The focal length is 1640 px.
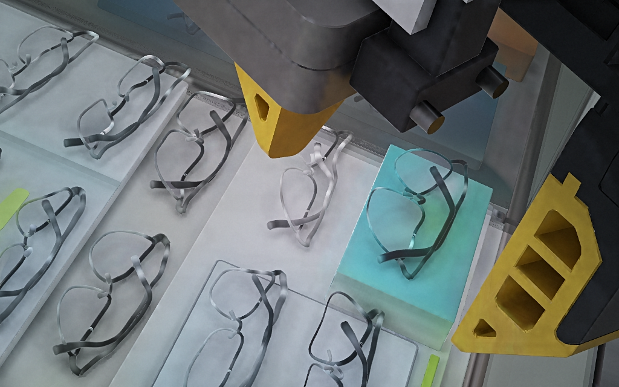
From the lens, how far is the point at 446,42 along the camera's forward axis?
0.277 m

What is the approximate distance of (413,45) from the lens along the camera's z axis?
283 mm

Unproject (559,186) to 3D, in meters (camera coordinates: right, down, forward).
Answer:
(0.051, -0.001, 0.332)

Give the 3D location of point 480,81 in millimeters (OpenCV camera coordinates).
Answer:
(31, -20, 293)

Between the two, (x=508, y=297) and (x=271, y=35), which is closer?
(x=271, y=35)

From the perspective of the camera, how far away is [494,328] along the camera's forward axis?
36.3 cm

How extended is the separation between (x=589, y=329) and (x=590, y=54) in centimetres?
6.0

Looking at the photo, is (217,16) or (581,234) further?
(581,234)

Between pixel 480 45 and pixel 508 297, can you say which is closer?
pixel 480 45

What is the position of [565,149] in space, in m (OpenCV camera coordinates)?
(0.051, -0.009, 0.327)

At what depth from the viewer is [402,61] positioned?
28.4cm

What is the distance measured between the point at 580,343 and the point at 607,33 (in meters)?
0.068

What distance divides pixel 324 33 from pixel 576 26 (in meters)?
0.064

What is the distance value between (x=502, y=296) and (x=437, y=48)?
0.097 m

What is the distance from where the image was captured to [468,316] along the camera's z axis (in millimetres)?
368

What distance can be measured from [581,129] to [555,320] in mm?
47

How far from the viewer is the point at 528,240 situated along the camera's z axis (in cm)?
34.4

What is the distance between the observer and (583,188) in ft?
1.074

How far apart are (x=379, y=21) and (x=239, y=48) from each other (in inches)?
1.08

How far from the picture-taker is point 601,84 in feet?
1.044

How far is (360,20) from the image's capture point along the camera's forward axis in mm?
282

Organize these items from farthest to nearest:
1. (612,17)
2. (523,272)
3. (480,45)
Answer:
(523,272)
(612,17)
(480,45)

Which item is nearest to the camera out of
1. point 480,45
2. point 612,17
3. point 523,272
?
point 480,45
